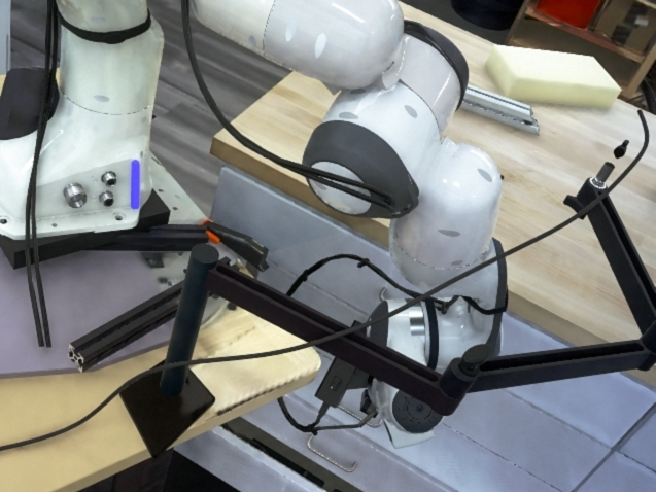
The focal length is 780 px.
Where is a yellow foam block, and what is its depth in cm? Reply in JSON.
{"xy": [578, 71], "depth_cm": 167.3}
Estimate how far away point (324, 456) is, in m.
1.537
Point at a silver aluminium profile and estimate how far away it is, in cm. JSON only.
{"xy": [498, 105], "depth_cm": 152.0}
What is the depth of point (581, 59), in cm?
172.4
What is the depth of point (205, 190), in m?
2.577
